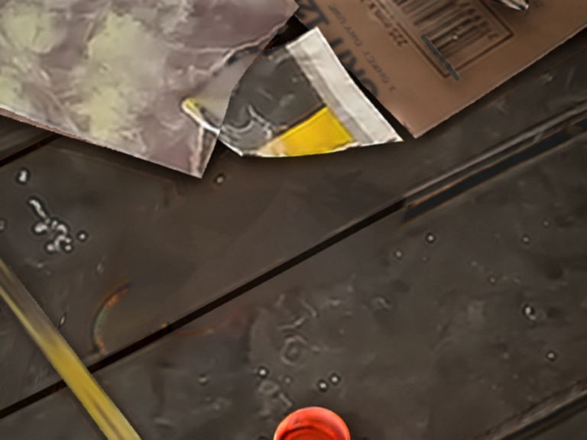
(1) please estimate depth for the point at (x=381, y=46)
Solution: Around 75.3 centimetres
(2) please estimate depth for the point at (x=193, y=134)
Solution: Around 73.0 centimetres
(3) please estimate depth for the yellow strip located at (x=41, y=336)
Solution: Around 69.2 centimetres
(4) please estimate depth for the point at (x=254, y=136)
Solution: Around 73.2 centimetres
